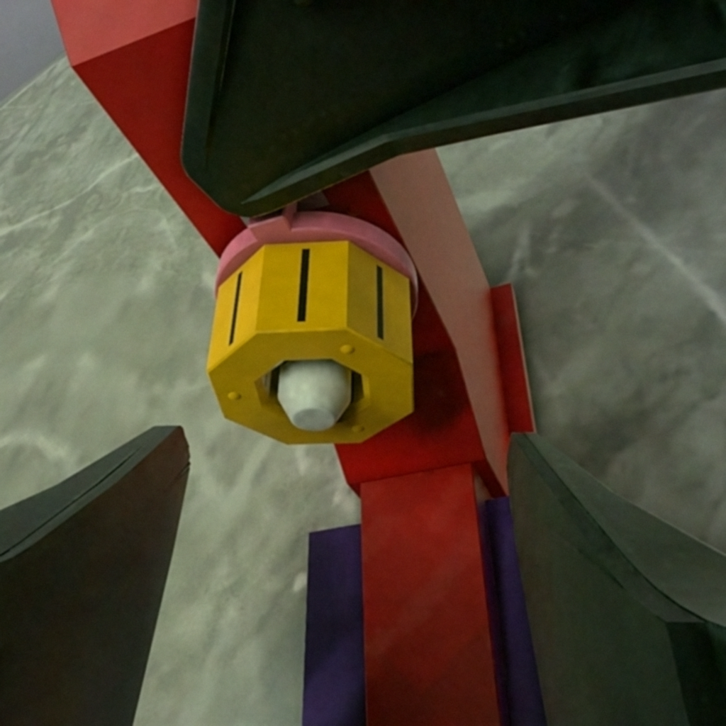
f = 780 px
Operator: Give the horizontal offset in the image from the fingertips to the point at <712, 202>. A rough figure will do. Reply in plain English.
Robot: My estimate is 4 inches to the right.
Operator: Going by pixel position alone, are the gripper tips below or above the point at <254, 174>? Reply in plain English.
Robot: In the photo, the gripper tips are below the point at <254, 174>.
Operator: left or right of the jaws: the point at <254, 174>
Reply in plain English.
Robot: Going by the photo, left.
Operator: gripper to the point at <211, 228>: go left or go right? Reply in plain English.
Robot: Left, that's it.
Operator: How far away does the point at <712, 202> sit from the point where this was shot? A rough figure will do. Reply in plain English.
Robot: 9 inches or so.
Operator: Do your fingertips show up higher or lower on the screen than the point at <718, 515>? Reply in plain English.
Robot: The fingertips are higher in the 2D image.
